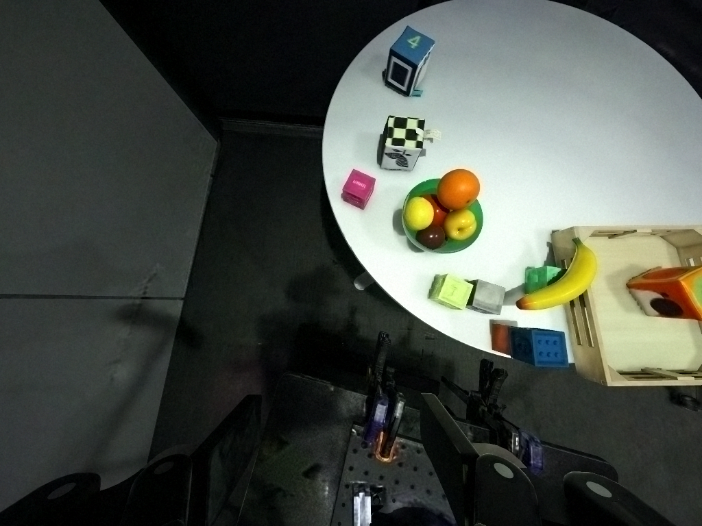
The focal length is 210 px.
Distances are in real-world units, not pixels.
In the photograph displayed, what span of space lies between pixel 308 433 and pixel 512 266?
1.739 feet

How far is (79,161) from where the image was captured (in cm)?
69.4

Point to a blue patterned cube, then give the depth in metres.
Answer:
[412, 51], 0.473 metres

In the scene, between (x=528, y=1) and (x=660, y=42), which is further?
(x=660, y=42)

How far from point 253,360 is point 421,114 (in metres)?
1.281

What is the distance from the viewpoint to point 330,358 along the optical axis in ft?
3.357

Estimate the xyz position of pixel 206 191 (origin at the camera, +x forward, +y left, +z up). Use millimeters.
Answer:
(1282, 880, 435)

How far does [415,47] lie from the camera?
476 mm

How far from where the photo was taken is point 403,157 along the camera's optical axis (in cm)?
46.1

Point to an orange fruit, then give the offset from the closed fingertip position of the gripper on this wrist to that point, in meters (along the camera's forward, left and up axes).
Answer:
[456, 197], offset (0.257, -0.187, 0.184)

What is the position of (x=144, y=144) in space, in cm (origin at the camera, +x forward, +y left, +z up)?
(89.5, 87.6, 50.4)

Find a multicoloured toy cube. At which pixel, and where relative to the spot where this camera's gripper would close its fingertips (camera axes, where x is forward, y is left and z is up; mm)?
(671, 290), offset (286, -599, 20)

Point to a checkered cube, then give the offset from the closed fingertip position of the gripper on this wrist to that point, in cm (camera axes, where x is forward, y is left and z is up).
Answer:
(400, 141), offset (32.6, -10.6, 32.1)

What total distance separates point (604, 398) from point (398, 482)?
1489mm

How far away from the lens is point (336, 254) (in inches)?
48.32

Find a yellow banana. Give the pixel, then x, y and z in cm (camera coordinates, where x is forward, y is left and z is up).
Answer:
(545, 299), at (37.5, -34.5, -6.5)

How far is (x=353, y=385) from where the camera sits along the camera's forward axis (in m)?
1.103

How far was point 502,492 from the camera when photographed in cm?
4.8

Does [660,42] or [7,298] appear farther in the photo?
[660,42]

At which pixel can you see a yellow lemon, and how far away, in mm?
(421, 208), 371 mm

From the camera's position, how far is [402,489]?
1.114ft

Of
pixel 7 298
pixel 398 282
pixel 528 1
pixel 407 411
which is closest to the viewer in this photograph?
pixel 407 411

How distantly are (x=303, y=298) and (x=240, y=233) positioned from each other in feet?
1.780
